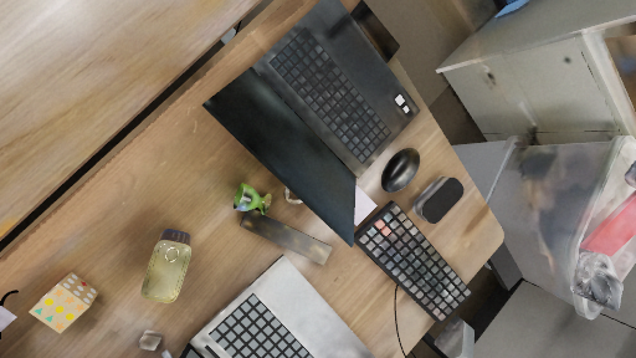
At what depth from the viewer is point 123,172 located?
1.937ft

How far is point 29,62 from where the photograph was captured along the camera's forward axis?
0.500 meters

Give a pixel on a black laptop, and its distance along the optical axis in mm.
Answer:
(280, 113), 607 mm

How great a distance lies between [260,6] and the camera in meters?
1.429

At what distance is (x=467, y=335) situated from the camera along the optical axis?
0.846 metres

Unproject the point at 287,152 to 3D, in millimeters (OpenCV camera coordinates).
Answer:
(-48, -42, 546)

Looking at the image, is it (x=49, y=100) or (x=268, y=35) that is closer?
(x=49, y=100)

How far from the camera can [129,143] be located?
58.9 centimetres

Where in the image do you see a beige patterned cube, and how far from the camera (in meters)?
[63, 311], 0.533 meters

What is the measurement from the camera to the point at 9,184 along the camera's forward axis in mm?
507

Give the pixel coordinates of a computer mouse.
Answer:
[403,160]

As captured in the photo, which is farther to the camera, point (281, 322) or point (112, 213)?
point (281, 322)

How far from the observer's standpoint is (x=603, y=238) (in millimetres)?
1054

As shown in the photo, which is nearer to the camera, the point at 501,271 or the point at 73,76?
the point at 73,76

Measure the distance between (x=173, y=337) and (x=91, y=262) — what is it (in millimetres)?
199

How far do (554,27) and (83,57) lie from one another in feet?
4.681

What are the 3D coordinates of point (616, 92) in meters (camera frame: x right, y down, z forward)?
(1.025, -0.296, 1.196)

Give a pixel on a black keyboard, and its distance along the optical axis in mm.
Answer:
(437, 285), 806 mm

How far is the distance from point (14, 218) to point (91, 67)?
249 millimetres

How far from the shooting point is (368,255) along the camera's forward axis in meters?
0.745

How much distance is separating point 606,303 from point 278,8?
1.066 meters
